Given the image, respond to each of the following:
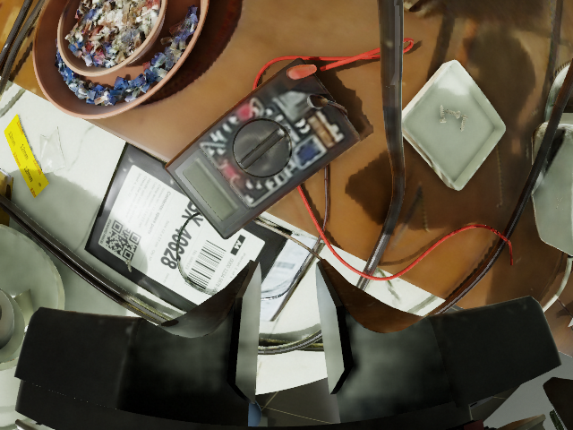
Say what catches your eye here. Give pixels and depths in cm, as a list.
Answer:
- black multimeter (248, 134): 19.1 cm
- thick black cables (471, 283): 24.3 cm
- small multicoloured scraps (107, 21): 16.0 cm
- white square lid (462, 154): 22.1 cm
- small terracotta dish (72, 63): 16.5 cm

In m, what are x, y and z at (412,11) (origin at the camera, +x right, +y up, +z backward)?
(0.105, 0.170, -0.189)

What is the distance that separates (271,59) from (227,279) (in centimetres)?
20.2

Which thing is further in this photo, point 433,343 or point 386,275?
point 386,275

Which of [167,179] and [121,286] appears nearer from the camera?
[167,179]

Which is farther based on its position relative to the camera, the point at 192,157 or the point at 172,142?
the point at 172,142

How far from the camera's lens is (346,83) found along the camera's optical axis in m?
0.207

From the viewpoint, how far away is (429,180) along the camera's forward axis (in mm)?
230

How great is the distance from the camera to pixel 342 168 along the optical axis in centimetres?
22.6

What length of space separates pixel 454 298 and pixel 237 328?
0.824 feet

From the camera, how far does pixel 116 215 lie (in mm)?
259

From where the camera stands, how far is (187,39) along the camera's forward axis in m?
0.191

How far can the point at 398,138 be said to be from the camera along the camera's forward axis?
143 mm

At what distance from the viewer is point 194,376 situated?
0.048m

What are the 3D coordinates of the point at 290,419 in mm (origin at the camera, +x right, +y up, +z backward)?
(23, -1182, -1417)

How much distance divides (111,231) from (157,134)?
4.77 inches

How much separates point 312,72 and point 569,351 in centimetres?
63.7

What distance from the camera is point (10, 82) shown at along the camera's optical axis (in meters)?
0.214
